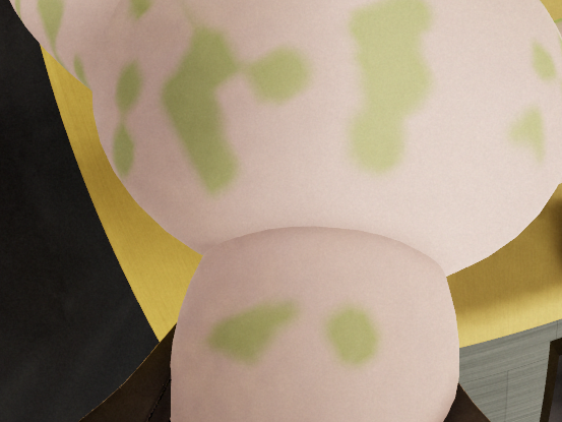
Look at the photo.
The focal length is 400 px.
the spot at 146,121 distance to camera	0.068 m
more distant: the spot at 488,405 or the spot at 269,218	the spot at 488,405
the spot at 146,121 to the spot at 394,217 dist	0.047 m
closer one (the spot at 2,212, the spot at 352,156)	the spot at 352,156
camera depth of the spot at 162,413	0.068 m
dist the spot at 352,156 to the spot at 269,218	0.018 m
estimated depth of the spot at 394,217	0.064 m
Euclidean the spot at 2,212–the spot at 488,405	1.745 m
